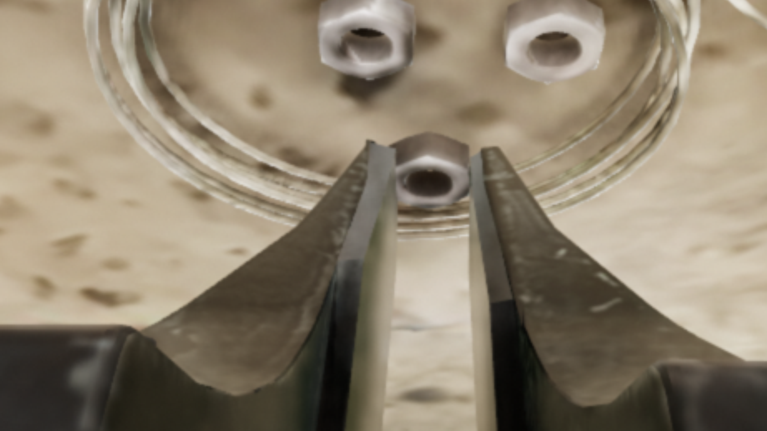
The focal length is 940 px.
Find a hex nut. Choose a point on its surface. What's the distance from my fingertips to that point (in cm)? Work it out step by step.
Where the fingertips would meet: at (429, 140), depth ~ 14.2 cm
Hex nut: at (378, 62), depth ~ 13.7 cm
Forward = object depth - fingertip depth = 13.7 - 14.2 = -0.5 cm
Right of the fingertips ~ -0.7 cm
Down from the fingertips ~ -1.2 cm
Straight-line distance = sqrt(forward**2 + right**2 + down**2) = sqrt((-0.5)**2 + (-0.7)**2 + (-1.2)**2) = 1.5 cm
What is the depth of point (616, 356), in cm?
7.1
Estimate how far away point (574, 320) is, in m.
0.081
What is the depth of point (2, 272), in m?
0.202
